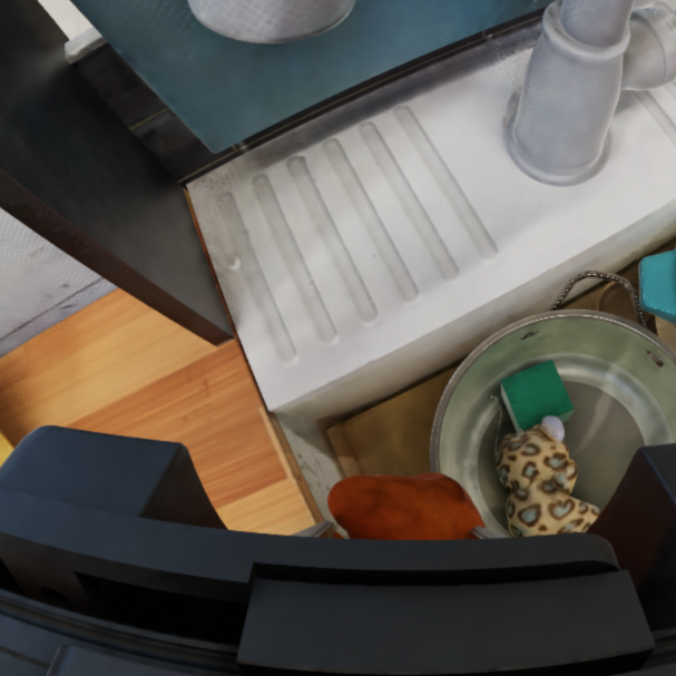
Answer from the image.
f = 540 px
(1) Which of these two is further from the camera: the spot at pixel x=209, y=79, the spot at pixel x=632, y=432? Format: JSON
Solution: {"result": "spot at pixel x=632, y=432"}
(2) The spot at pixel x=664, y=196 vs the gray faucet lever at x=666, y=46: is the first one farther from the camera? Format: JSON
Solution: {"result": true}
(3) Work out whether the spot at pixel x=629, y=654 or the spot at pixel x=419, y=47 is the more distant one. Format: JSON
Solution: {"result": "spot at pixel x=419, y=47"}
